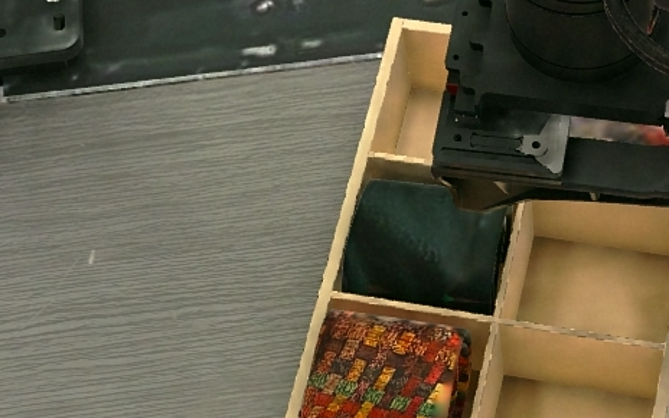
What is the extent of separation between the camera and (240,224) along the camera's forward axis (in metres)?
1.06

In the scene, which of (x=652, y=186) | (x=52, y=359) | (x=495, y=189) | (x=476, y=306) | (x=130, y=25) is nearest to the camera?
(x=652, y=186)

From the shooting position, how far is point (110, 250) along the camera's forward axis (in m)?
1.06

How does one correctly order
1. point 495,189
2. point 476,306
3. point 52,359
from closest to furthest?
point 495,189, point 476,306, point 52,359

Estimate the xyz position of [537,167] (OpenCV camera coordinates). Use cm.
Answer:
(7.7, -1.6, 82.0)

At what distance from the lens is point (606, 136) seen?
38.87 inches

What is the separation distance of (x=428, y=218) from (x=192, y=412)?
0.475 feet

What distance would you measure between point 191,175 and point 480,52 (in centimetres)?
27.6

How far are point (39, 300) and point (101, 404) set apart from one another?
6.6 centimetres

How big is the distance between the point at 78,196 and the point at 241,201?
0.08m

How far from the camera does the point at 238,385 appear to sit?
101.3cm

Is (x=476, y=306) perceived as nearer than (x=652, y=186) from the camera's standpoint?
No

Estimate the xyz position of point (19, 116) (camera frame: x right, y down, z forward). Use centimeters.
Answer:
(-15.9, -4.7, 110.4)

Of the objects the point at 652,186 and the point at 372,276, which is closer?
the point at 652,186

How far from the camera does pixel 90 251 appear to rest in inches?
41.67

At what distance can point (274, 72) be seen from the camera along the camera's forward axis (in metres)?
1.10

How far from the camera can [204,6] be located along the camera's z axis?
112.2 cm

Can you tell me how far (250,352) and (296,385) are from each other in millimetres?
79

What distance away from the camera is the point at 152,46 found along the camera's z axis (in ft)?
3.65

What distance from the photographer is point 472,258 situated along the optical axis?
961 millimetres

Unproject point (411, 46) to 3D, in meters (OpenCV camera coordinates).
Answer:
(0.037, -0.079, 1.049)

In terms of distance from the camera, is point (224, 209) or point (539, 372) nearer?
point (539, 372)

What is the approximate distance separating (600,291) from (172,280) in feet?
0.67
